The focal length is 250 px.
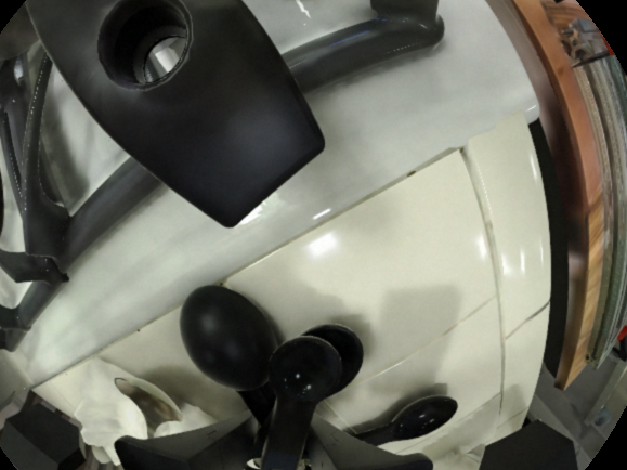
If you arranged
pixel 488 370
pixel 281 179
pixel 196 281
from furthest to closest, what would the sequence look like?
1. pixel 488 370
2. pixel 196 281
3. pixel 281 179

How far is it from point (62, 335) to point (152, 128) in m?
0.198

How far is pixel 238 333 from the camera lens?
82 mm

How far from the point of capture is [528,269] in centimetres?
10.5

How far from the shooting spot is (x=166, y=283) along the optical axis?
9.5cm

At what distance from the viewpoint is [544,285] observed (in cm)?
10.8

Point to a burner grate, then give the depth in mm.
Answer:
(38, 197), 62 mm

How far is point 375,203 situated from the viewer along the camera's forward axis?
90 millimetres

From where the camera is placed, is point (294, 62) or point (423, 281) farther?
point (423, 281)

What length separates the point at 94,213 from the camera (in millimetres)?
80

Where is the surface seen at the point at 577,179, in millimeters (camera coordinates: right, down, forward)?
(261, -56, 145)

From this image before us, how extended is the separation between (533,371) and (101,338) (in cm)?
31.7

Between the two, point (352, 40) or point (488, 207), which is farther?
point (488, 207)

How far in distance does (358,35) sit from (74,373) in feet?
0.836

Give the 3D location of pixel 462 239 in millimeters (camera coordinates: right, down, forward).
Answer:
(66, 2, 97)

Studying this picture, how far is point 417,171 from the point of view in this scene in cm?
8.9

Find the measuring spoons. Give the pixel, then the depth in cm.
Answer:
(321, 371), 7.9 cm

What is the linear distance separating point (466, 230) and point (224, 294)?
0.103 meters

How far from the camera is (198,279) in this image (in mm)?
95

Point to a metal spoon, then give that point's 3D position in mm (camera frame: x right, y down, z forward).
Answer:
(159, 412), at (-88, 103, 101)
